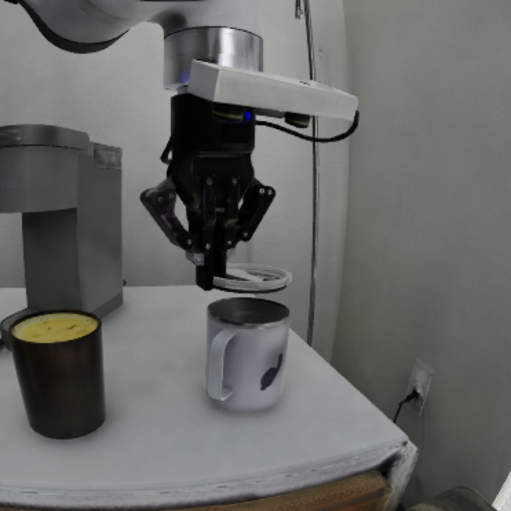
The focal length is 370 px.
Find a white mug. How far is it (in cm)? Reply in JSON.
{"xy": [238, 328], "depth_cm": 34.1}
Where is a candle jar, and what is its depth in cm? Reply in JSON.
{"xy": [46, 369], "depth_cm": 27.9}
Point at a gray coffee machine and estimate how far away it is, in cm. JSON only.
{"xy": [42, 185], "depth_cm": 43.3}
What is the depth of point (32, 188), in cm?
42.5
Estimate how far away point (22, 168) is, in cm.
41.5
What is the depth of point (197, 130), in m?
0.281
